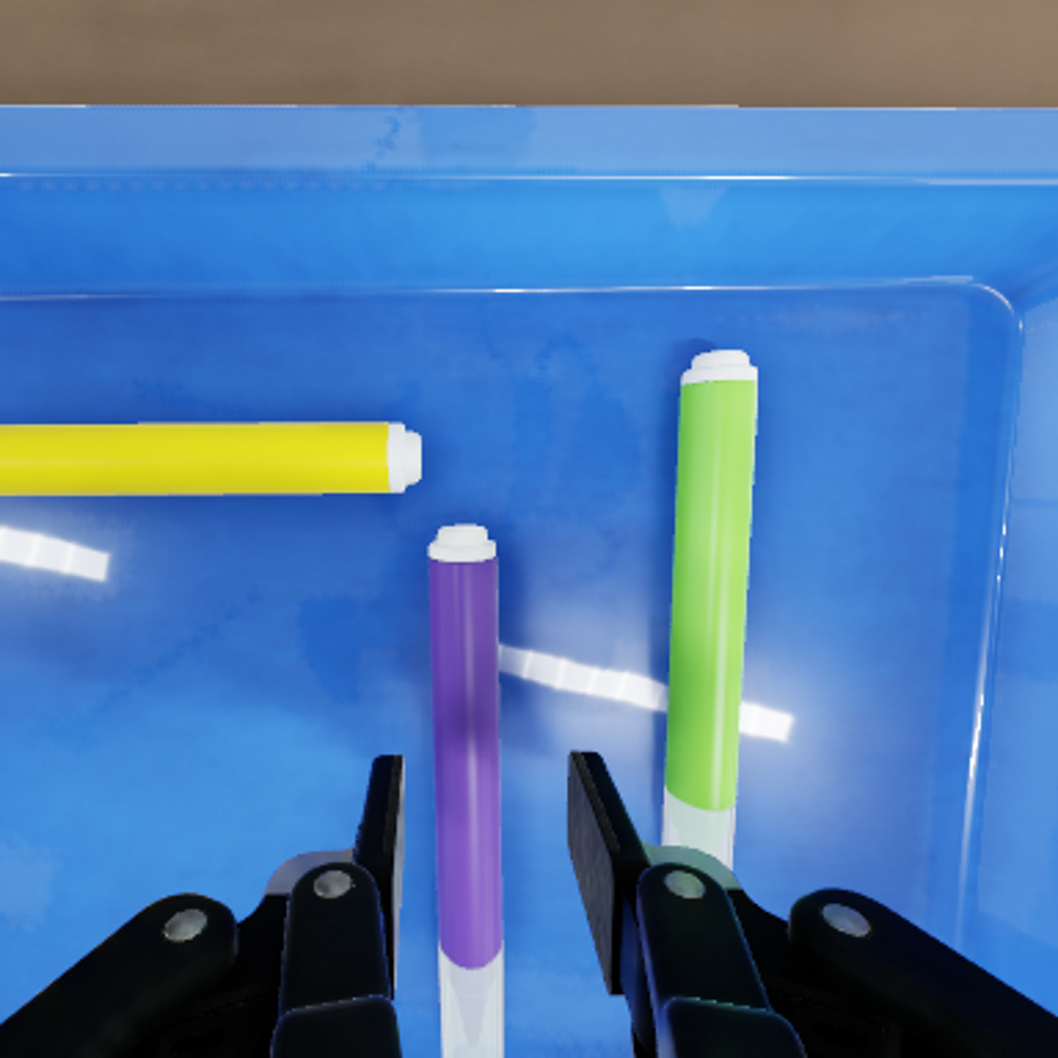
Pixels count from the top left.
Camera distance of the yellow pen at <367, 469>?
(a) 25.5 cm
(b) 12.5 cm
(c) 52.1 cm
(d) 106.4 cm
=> b
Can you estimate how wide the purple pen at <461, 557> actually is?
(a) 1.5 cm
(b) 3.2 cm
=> a
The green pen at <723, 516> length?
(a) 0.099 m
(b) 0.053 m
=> a
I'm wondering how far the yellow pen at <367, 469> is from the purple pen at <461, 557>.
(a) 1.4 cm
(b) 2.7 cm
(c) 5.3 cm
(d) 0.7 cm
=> b
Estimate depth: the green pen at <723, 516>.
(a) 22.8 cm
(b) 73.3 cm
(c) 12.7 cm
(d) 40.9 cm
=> c
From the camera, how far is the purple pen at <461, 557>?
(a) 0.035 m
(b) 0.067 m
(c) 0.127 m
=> c
